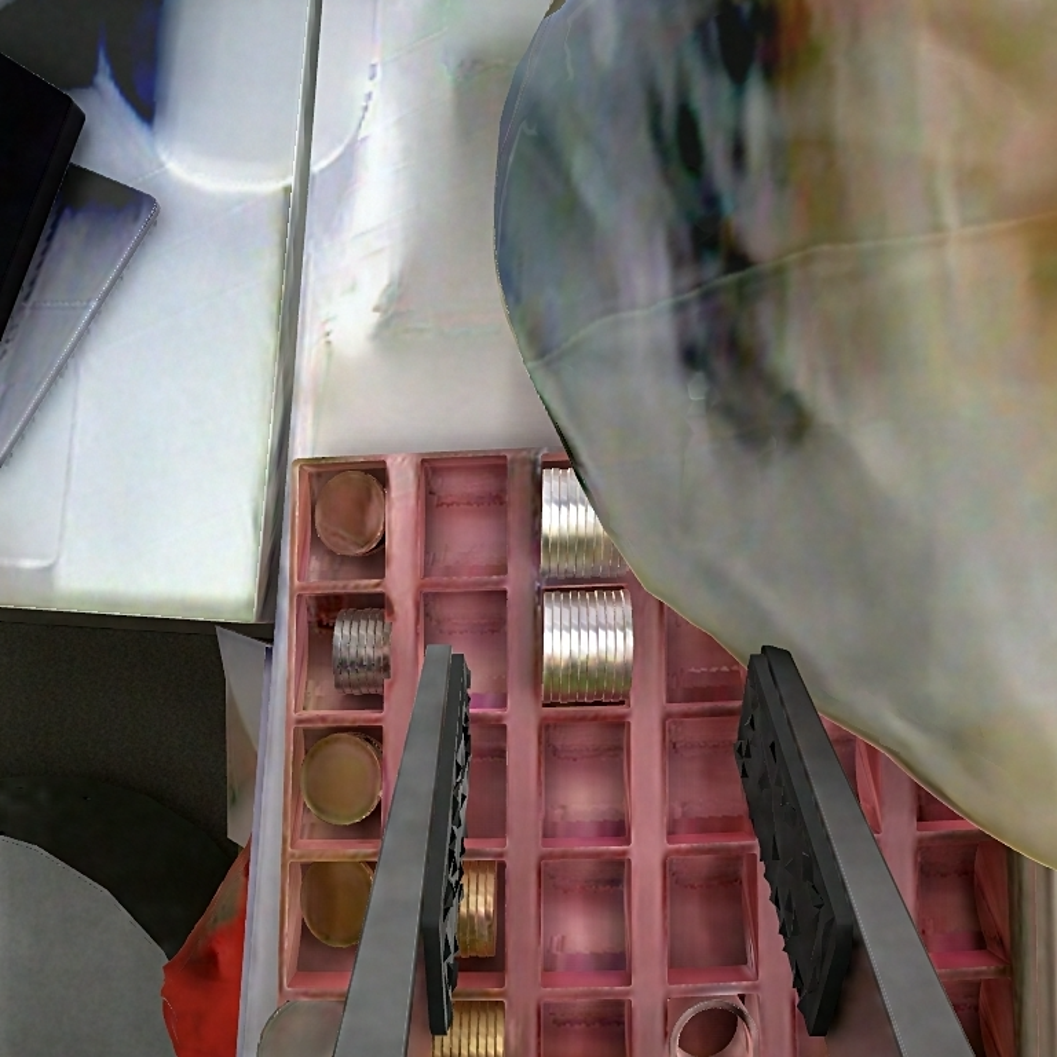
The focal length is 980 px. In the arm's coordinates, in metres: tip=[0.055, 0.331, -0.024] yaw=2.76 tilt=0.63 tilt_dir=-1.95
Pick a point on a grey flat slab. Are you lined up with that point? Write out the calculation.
Grey flat slab: pixel (94, 208)
Spot straight below the gripper: (588, 687)
Offset right in the image ≈ -0.122 m
Offset up in the image ≈ 0.117 m
Image right, in the arm's axes = (cos(yaw), sin(yaw)) = (cos(2.76), sin(2.76)) = (-0.928, 0.372)
Image up, in the arm's axes = (-sin(yaw), cos(yaw)) = (-0.372, -0.928)
Move = offset right × image right + offset up × image up = -0.122 × (-0.928, 0.372) + 0.117 × (-0.372, -0.928) = (0.070, -0.154) m
New position = tip + move = (0.055, 0.331) + (0.070, -0.154) = (0.125, 0.177) m
Distance to move = √(0.070² + (-0.154)²) = 0.169 m
Lined up (within 0.02 m)? 0.169 ≥ 0.02, so no
